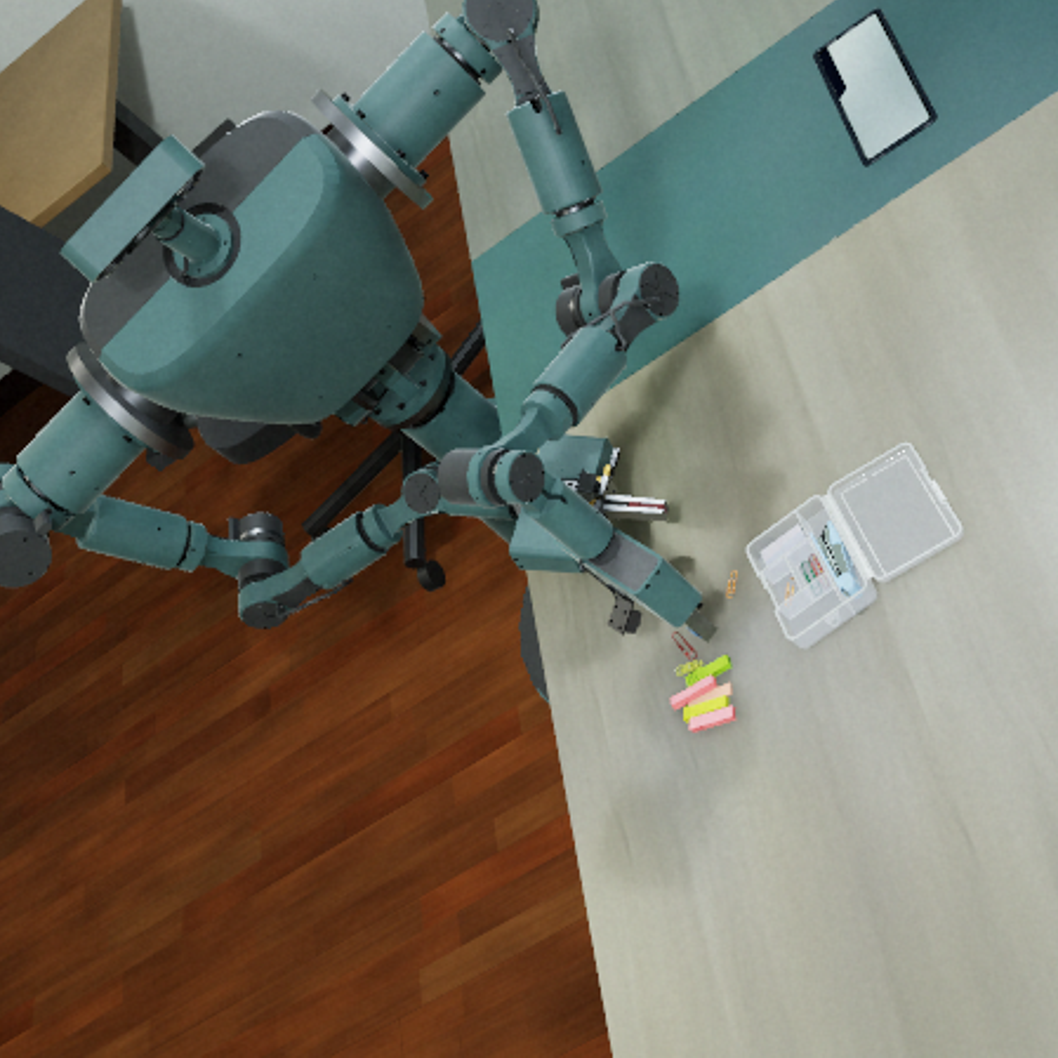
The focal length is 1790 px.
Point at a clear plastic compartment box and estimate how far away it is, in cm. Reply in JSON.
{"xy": [884, 514], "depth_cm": 177.0}
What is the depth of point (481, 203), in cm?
254.7
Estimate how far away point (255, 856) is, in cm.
328.8
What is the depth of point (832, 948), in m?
1.558
